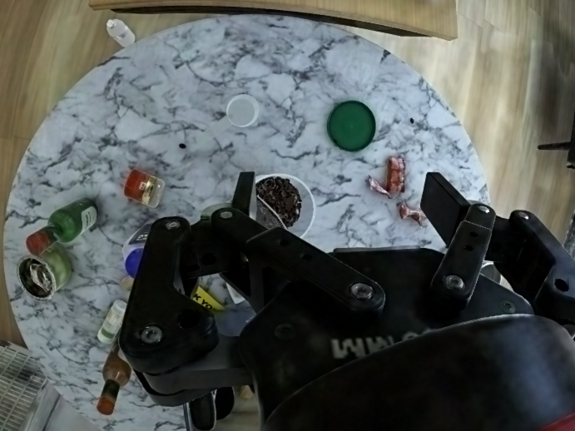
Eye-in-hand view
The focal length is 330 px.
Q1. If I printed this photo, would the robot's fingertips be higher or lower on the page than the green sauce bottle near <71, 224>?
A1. higher

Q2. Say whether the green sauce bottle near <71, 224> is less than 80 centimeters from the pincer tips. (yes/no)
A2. yes

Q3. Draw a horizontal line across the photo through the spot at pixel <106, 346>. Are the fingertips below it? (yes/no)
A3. no

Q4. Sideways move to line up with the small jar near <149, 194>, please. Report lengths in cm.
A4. left 21.9 centimeters

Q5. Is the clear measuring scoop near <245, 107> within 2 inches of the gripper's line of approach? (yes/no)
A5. no

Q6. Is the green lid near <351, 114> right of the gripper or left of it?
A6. right

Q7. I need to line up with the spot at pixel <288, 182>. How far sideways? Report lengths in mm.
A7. left 19 millimeters

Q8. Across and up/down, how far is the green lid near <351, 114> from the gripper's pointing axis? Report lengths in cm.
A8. right 9.0 centimeters, then down 5.5 centimeters

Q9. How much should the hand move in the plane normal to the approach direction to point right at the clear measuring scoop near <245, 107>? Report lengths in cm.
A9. left 8.2 centimeters, then down 3.8 centimeters

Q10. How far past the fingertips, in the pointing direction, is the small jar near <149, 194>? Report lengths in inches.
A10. around 9.6 inches

